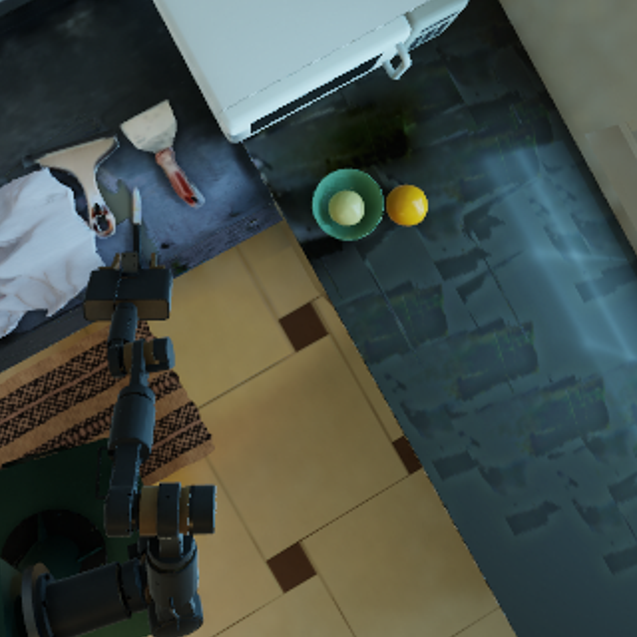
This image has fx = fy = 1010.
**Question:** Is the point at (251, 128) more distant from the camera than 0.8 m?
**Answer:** yes

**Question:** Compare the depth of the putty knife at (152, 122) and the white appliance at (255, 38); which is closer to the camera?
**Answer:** white appliance

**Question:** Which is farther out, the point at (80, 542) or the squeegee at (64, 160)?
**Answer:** point at (80, 542)

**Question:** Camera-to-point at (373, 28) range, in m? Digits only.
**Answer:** 1.61

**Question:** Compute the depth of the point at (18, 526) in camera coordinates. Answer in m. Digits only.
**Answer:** 2.58

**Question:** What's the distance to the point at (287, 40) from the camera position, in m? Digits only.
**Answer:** 1.60

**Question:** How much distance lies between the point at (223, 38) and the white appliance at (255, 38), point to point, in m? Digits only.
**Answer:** 0.05

